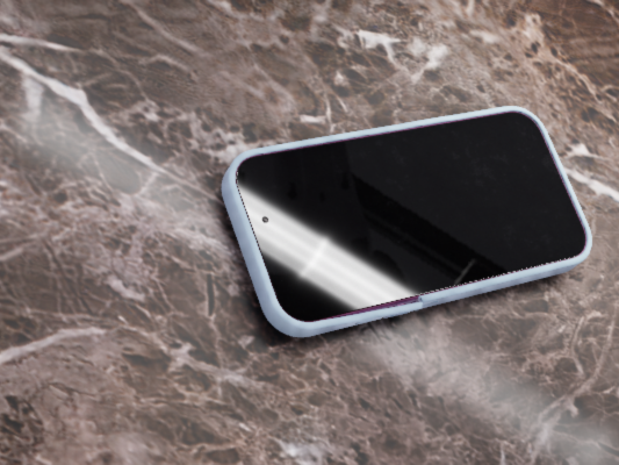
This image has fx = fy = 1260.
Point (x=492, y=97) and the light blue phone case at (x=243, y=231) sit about 14.9 cm from each other.
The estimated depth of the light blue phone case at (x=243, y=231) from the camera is 47.4 cm.
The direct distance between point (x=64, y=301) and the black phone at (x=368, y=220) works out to 12.3 cm.
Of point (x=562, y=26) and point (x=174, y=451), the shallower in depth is point (x=174, y=451).
